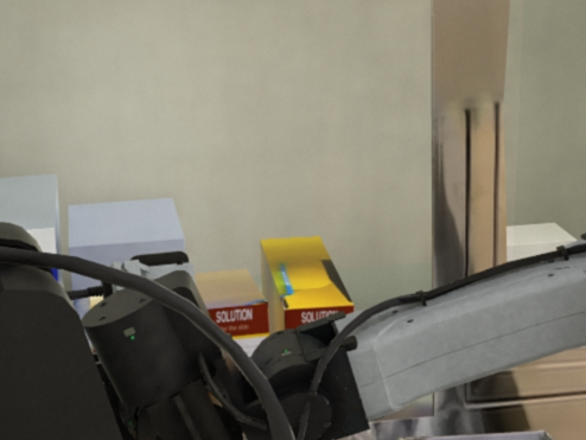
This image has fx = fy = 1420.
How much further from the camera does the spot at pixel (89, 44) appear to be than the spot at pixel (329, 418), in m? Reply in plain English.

Along the optical axis, the spot at pixel (89, 44) is offset behind the spot at pixel (329, 418) by 0.526m.

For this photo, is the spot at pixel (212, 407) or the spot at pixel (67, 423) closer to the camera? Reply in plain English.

When the spot at pixel (212, 407) and the spot at pixel (67, 423) are compared by distance to the camera, the closer is the spot at pixel (67, 423).

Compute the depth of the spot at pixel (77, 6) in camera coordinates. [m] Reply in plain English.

The camera depth at the spot at pixel (77, 6) is 1.366m.

